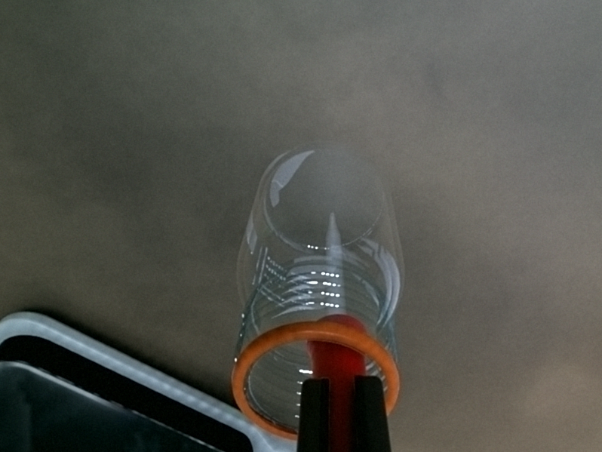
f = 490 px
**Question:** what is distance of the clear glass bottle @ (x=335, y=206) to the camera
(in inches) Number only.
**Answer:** 5.9

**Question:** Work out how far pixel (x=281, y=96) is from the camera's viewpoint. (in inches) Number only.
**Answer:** 7.4

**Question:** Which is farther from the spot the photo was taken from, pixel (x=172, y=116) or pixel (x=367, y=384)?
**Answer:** pixel (x=172, y=116)

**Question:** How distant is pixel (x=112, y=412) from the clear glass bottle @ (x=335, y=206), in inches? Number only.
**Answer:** 6.5

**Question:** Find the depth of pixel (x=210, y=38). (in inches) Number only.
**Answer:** 7.0

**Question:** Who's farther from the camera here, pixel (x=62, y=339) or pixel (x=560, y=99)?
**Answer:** pixel (x=62, y=339)

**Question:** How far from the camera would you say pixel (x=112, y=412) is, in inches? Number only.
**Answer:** 9.6

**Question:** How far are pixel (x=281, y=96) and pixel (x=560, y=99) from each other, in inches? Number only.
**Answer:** 4.2

